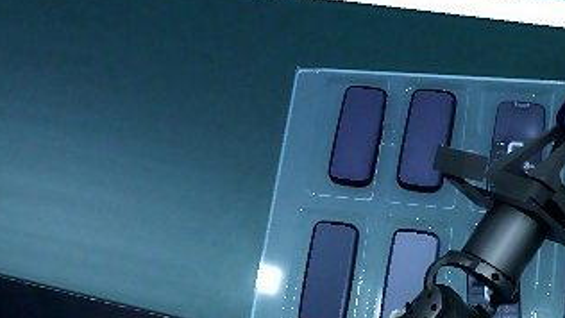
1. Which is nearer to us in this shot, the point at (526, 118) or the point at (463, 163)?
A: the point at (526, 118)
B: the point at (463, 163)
B
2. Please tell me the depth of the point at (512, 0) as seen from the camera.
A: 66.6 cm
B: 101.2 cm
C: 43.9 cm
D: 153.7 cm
B
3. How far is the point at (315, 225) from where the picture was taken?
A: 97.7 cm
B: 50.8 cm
A
